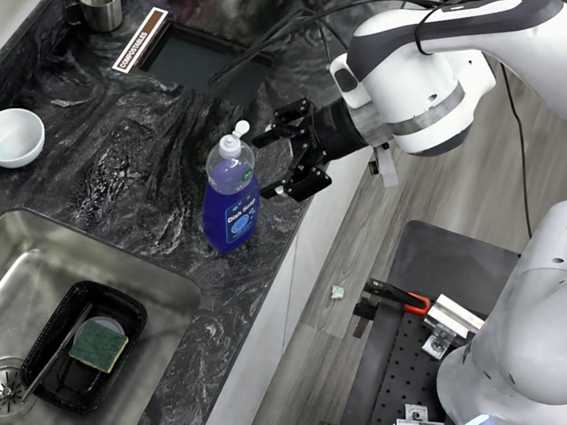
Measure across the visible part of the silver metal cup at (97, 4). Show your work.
Real span ≈ 10.8 cm
Endpoints: (65, 4), (121, 4)
Span in pixels = 121 - 65 = 56 px
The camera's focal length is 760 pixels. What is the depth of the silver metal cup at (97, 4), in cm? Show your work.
Depth = focal length × real span / span in pixels = 760 × 10.8 / 56 = 146.6 cm
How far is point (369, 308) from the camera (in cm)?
134.1
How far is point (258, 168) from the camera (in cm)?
136.2
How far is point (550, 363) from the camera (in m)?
0.784
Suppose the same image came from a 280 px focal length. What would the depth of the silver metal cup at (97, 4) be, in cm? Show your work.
Depth = focal length × real span / span in pixels = 280 × 10.8 / 56 = 54.0 cm
